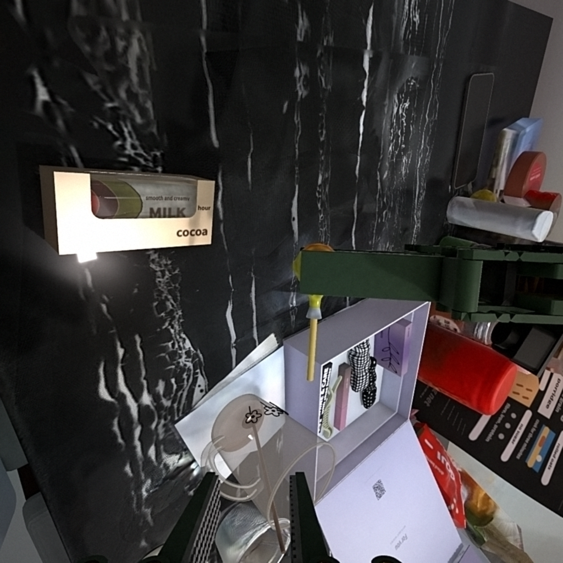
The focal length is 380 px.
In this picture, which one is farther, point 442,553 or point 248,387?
point 442,553

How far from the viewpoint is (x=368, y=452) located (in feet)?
1.82

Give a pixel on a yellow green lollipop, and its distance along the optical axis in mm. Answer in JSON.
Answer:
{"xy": [315, 309], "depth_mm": 220}

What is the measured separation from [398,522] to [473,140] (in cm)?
58.1

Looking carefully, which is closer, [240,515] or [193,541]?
[193,541]

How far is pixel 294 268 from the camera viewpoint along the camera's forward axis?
217 mm

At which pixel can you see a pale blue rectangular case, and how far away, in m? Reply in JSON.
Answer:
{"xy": [506, 155], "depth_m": 0.615}

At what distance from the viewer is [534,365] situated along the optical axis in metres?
0.21

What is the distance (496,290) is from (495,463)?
0.56m

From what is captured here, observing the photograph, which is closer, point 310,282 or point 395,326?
point 310,282

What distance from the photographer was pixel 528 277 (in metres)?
0.19

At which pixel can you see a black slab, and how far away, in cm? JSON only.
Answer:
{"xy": [460, 177], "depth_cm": 59.0}

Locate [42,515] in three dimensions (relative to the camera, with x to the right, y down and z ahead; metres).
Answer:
(-0.399, 0.391, 0.630)

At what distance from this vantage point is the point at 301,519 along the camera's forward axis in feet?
0.50

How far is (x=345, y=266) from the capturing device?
7.79 inches

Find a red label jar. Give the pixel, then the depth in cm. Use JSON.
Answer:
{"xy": [532, 175], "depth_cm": 62.1}

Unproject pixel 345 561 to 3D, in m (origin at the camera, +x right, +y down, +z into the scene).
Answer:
(0.082, 0.360, 0.486)

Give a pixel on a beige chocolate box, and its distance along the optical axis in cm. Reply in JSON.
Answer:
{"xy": [116, 202], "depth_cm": 22.8}

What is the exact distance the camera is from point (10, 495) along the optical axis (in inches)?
22.32

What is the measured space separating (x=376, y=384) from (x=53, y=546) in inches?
24.50

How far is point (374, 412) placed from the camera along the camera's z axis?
62.4 centimetres

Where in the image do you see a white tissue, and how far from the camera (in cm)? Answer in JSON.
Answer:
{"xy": [196, 422], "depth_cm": 37.3}

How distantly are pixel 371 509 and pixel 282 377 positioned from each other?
0.847 ft
